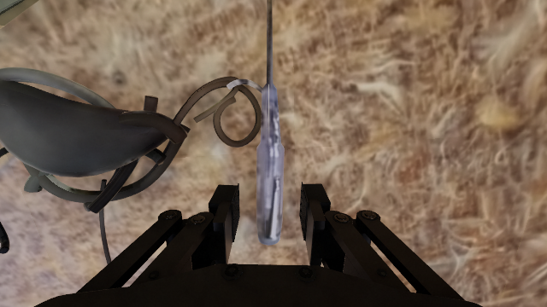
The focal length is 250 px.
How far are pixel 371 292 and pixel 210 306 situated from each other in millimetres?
32

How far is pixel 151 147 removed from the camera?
111mm

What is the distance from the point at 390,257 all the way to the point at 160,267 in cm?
6.0

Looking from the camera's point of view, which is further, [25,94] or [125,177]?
[125,177]

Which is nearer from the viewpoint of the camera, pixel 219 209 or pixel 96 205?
pixel 219 209

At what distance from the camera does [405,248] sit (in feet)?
0.226

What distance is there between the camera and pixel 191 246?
2.76 inches

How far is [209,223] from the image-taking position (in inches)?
3.16

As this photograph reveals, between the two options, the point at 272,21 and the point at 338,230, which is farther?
the point at 272,21

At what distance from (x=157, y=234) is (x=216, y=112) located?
61mm

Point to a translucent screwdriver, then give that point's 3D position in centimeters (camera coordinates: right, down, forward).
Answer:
[270,228], at (-0.2, 4.0, 13.4)

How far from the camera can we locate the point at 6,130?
0.088 metres

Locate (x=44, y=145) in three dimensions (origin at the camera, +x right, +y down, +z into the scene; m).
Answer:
(-0.084, -0.003, 0.092)

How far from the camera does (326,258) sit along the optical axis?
0.281 feet

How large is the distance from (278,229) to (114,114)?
0.094 meters

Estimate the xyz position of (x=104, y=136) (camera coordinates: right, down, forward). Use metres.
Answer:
(-0.066, -0.007, 0.099)

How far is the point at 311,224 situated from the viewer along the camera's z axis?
0.277 feet

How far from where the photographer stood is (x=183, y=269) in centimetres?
6.7
